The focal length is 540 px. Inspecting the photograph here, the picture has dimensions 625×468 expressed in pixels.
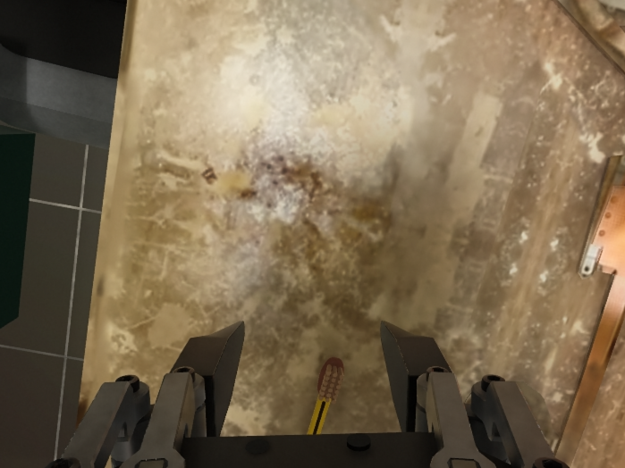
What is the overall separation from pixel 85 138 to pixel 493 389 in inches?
30.25

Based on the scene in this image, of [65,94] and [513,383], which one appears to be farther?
[65,94]

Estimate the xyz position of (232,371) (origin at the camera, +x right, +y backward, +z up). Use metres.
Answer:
(-0.026, -0.174, -0.044)

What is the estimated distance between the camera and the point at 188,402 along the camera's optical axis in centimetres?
11.8

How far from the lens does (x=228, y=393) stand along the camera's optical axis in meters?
0.166

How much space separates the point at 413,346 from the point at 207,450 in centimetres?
7.4

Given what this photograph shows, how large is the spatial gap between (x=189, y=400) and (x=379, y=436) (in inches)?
1.67

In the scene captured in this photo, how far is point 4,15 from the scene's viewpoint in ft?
2.236

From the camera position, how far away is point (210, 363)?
5.85 inches

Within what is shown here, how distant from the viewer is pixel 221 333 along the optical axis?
17.4 cm

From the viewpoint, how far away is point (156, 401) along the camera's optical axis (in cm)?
11.1

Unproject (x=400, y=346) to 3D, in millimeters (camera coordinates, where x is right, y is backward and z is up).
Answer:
(26, -159, -33)

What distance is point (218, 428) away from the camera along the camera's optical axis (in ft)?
0.489

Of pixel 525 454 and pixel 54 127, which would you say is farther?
pixel 54 127

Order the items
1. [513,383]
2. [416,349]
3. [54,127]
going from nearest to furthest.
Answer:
[513,383] → [416,349] → [54,127]

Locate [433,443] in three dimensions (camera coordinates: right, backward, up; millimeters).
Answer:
(24, -106, -41)

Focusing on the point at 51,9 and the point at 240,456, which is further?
the point at 51,9

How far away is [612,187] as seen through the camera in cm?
24.1

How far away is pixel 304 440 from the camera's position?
0.356ft

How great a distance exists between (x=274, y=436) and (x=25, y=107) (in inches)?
29.44

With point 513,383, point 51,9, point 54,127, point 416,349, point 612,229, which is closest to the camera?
point 513,383

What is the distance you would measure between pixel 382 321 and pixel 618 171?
0.437 ft
